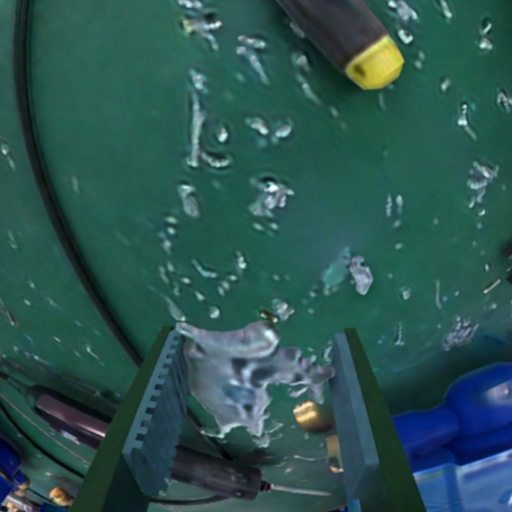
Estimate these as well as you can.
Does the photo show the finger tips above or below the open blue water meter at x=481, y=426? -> In the photo, the finger tips are above the open blue water meter at x=481, y=426.
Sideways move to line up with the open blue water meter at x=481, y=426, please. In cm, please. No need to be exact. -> About 13 centimeters to the right, I think.
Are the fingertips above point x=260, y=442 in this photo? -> Yes.
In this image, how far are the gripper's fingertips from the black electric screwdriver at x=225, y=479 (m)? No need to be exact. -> About 0.18 meters straight-line.
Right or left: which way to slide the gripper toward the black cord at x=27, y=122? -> I'd say left.
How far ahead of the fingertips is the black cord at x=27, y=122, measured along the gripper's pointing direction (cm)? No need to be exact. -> Roughly 7 centimeters ahead of the tips.
